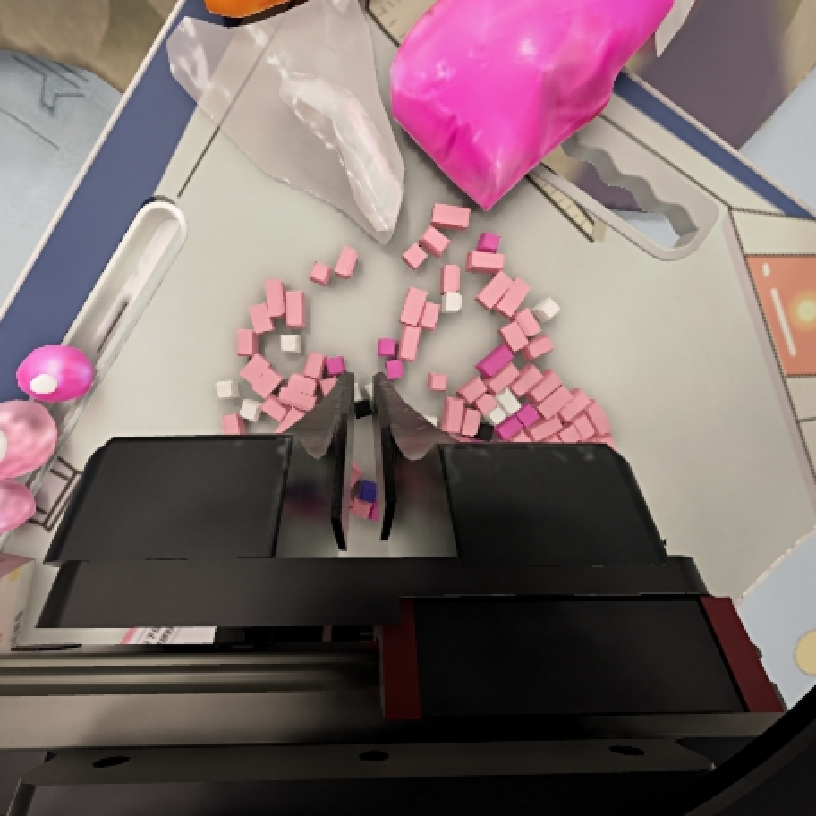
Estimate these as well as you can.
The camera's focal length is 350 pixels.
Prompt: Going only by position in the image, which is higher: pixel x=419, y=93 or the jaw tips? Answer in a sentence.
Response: Pixel x=419, y=93 is higher in the image.

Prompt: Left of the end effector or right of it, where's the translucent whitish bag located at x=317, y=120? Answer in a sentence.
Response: With the gripper as reference, the translucent whitish bag located at x=317, y=120 sits to the left.

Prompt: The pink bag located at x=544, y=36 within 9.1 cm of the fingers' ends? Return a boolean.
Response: False

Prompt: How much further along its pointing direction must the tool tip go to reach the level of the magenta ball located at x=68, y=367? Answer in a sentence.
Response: The gripper's remaining advance to be level with the magenta ball located at x=68, y=367 is 0.7 cm.

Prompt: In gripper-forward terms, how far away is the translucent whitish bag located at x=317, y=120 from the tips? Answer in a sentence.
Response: Moving straight along its axis, the tool tip reaches the level of the translucent whitish bag located at x=317, y=120 after 8.4 cm.

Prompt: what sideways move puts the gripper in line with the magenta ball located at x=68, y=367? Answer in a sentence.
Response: The arm's lateral step to align the jaws with the magenta ball located at x=68, y=367 is 12.9 cm to the left.

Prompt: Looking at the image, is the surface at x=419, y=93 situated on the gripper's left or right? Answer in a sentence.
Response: In this image, the surface at x=419, y=93 sits on the gripper's right.

